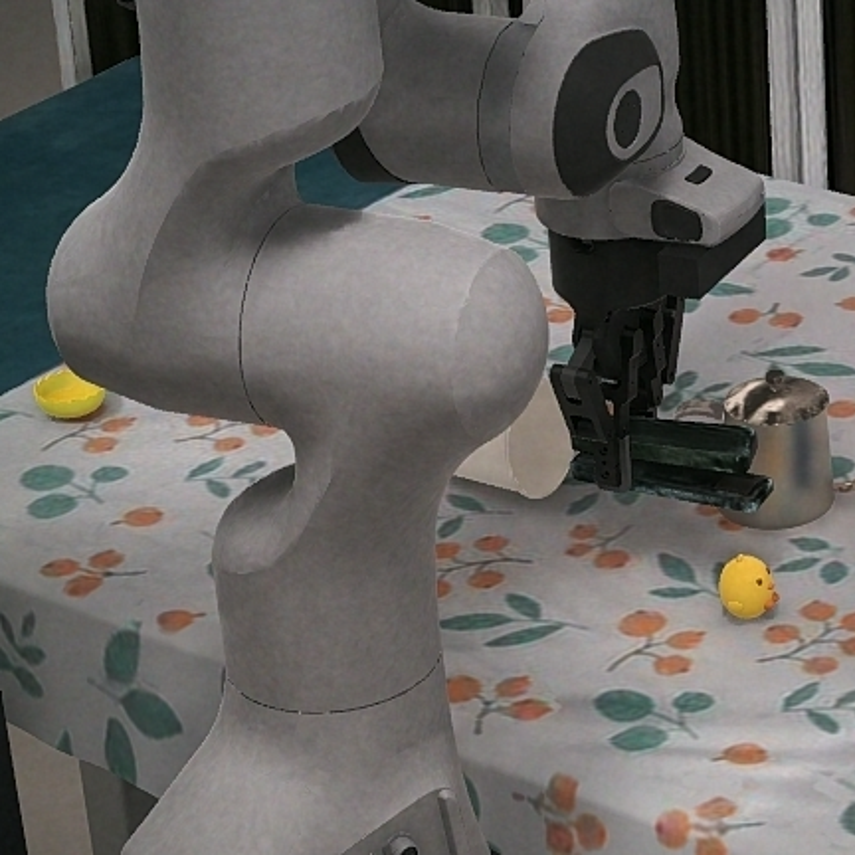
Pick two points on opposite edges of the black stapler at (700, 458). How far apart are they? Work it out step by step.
Actual span ≈ 4.8 cm
Opposite edges: (696, 502), (704, 421)
Span in pixels = sqrt((704 - 696)^2 + (502 - 421)^2) = 81 px
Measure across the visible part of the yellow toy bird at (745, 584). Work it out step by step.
Actual span ≈ 3.6 cm
Opposite edges: (736, 558), (756, 615)
Span in pixels = sqrt((756 - 736)^2 + (615 - 558)^2) = 60 px
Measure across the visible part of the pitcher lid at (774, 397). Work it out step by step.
Actual span ≈ 6.5 cm
Opposite edges: (724, 397), (829, 397)
Span in pixels = 829 - 724 = 105 px
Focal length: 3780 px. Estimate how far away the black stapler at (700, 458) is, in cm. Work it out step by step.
Distance from the camera = focal length * actual span / span in pixels = 3780 * 4.8 / 81 = 224.0 cm
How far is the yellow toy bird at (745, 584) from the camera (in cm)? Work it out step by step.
Distance from the camera = focal length * actual span / span in pixels = 3780 * 3.6 / 60 = 226.8 cm
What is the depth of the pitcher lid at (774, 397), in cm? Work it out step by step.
Distance from the camera = focal length * actual span / span in pixels = 3780 * 6.5 / 105 = 234.0 cm
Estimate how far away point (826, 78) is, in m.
3.141
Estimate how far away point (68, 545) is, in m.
2.360
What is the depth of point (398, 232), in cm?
178.4
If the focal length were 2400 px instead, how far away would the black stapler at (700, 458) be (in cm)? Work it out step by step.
Distance from the camera = focal length * actual span / span in pixels = 2400 * 4.8 / 81 = 142.2 cm
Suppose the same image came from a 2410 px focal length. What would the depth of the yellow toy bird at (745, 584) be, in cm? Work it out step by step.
Distance from the camera = focal length * actual span / span in pixels = 2410 * 3.6 / 60 = 144.6 cm
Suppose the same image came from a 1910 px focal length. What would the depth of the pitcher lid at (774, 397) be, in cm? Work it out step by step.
Distance from the camera = focal length * actual span / span in pixels = 1910 * 6.5 / 105 = 118.2 cm
